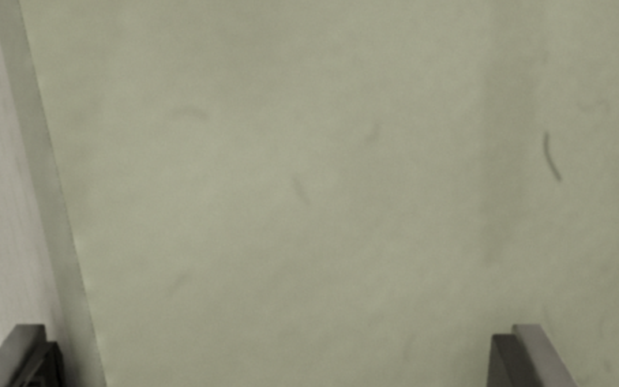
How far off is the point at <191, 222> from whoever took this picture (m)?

Roughly 0.100 metres.

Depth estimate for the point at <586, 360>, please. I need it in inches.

Looks like 5.5 inches.

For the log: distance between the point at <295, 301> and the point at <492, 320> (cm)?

approx 3.8 centimetres

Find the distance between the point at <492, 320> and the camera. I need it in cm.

The point at <492, 320> sits about 12.7 centimetres away.

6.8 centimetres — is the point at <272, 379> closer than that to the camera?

No

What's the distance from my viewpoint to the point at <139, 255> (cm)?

Around 9.6 centimetres.

